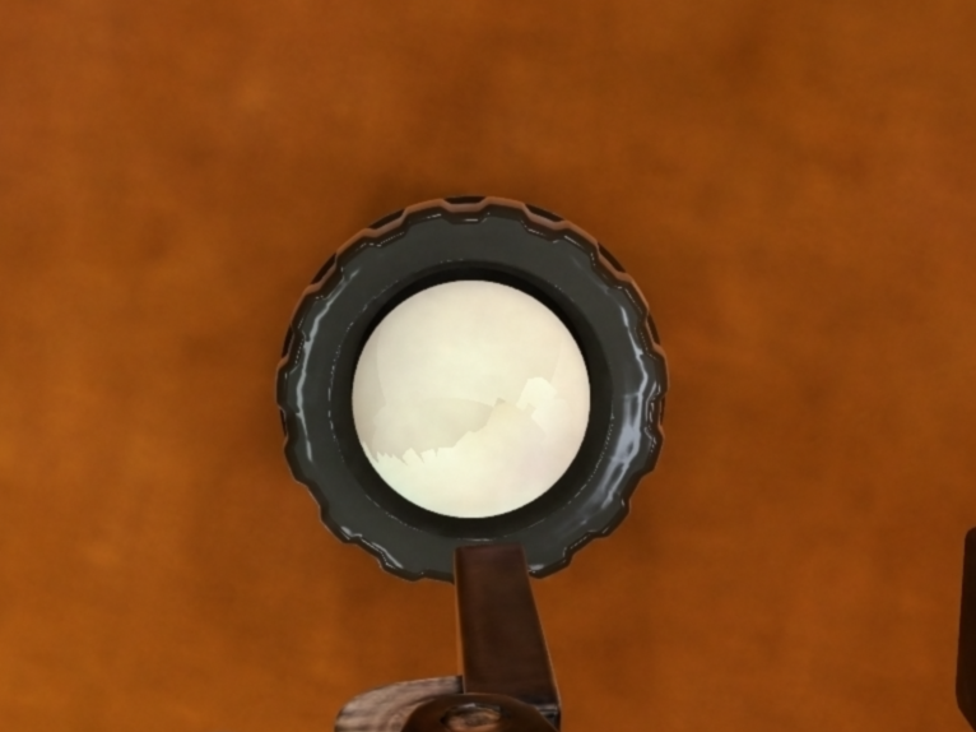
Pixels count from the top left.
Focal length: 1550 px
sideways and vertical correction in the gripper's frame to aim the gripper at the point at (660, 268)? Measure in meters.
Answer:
right 0.014 meters, up 0.012 meters
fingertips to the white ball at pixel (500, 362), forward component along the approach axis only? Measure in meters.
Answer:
approximately 0.055 meters
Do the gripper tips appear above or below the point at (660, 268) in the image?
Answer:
below
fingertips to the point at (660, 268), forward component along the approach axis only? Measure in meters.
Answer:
approximately 0.130 meters
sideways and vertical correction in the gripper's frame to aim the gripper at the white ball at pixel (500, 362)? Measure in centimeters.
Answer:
left 2.1 centimeters, up 1.4 centimeters
